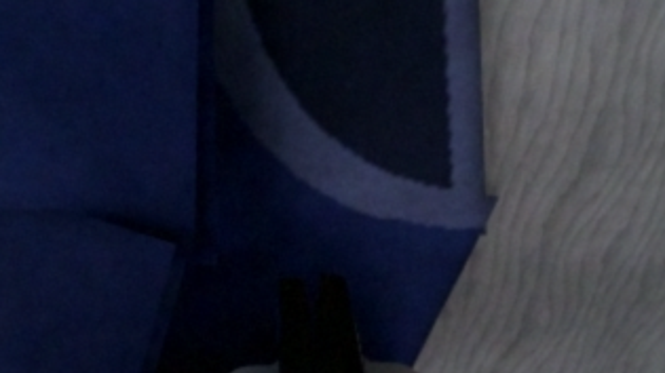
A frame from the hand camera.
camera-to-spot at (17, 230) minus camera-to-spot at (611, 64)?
-2.8 cm
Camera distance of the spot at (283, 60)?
13.6 cm
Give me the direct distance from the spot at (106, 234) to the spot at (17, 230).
2.4 cm
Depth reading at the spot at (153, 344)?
11.9 cm
